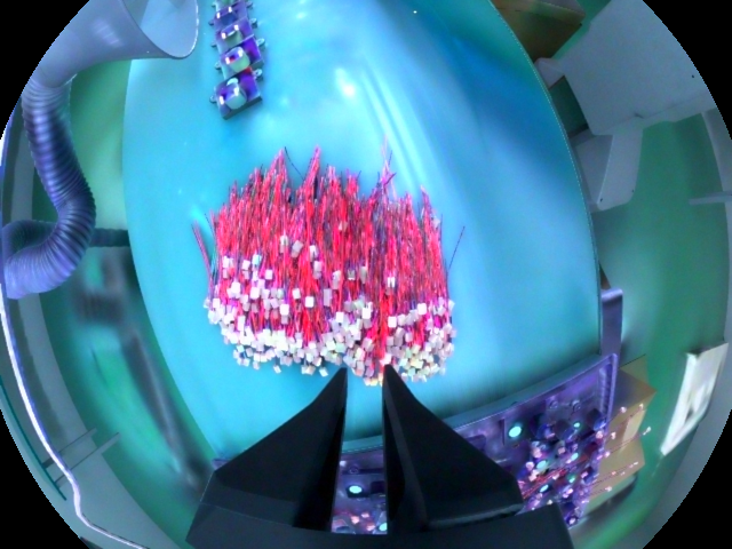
**Distance of the module at (587, 412) from the gripper fingertips? Measure in mm.**
Around 229mm, I'd say.

**Is point (335, 229) left or right of the robot hand?**
Left, I think.

**gap between jaw tips and the purple module at (229, 100)? Measure in mm.**
197mm away.

